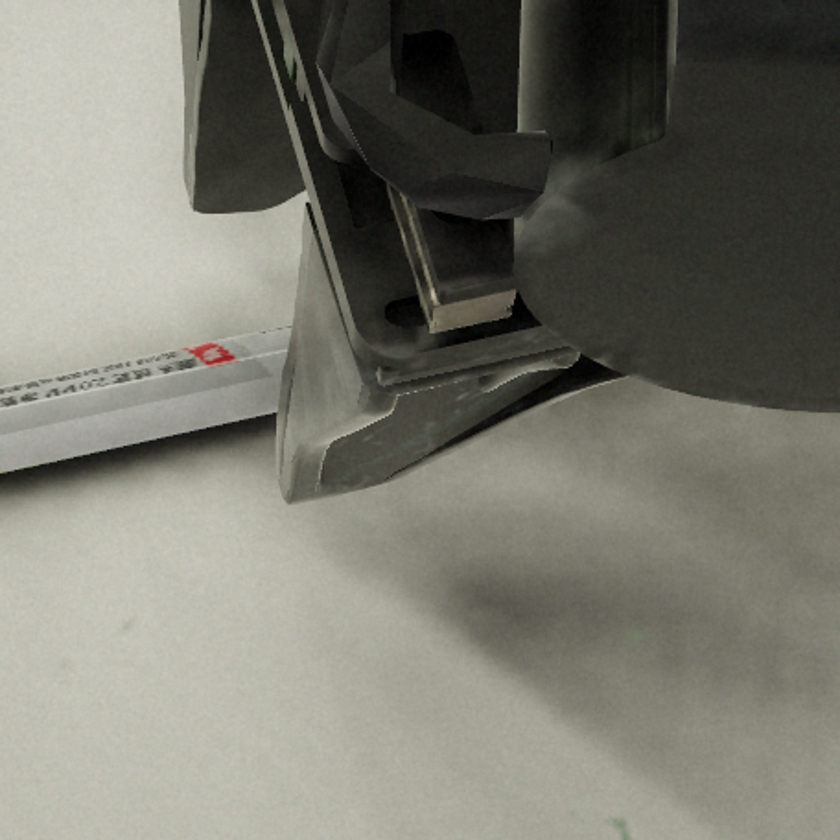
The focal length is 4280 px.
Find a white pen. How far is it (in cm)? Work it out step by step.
Position in the image: (72, 408)
Endpoints: (137, 357), (154, 438)
Size in pixels = sqrt((154 - 137)^2 + (438 - 357)^2) = 83 px
Real size ≈ 1.0 cm
Depth = focal length * real size / size in pixels = 4280 * 1.0 / 83 = 51.6 cm
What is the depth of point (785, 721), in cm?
54.0
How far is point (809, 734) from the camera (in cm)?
53.9
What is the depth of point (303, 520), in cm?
54.8
